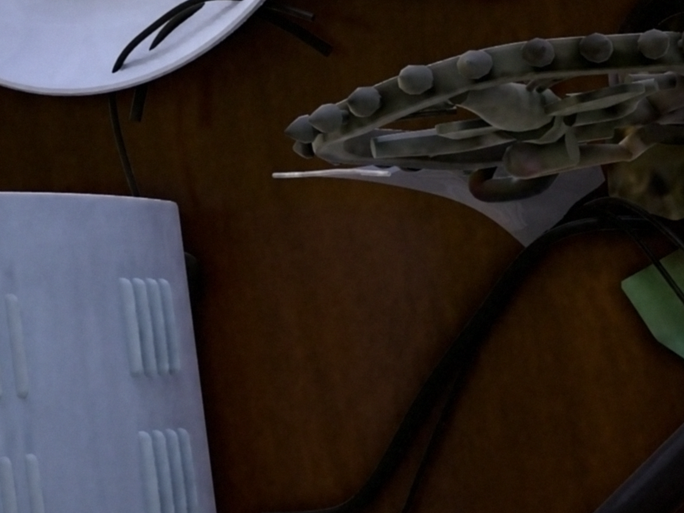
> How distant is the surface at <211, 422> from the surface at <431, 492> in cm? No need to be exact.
9cm.
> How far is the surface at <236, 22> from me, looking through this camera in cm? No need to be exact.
114cm.
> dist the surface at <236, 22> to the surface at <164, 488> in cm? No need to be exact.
17cm.
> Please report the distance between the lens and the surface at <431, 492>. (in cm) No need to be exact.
114cm.
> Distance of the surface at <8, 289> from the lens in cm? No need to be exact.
104cm.
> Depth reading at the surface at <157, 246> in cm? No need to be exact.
113cm.
